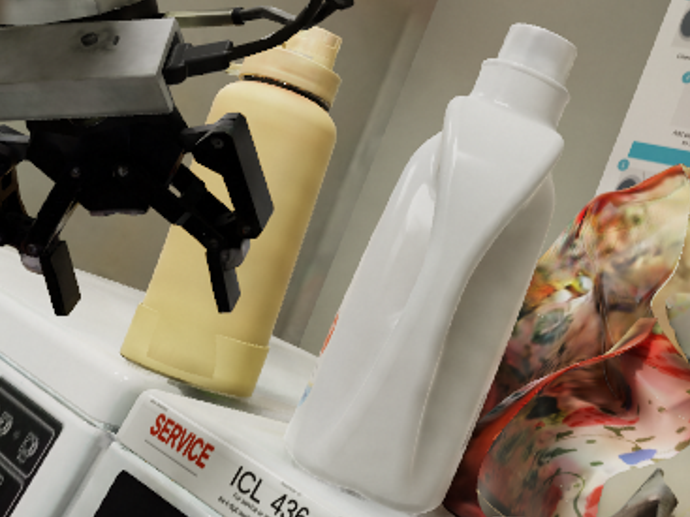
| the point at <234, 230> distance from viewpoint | 21.8 inches |
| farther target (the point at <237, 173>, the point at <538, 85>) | The point at <538, 85> |
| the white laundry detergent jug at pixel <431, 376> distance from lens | 23.2 inches |
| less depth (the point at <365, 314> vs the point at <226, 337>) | The point at <365, 314> |
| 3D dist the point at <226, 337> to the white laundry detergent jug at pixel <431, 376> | 7.2 inches |
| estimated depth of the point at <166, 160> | 21.3 inches |
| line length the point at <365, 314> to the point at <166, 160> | 6.0 inches |
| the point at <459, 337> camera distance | 24.3 inches |
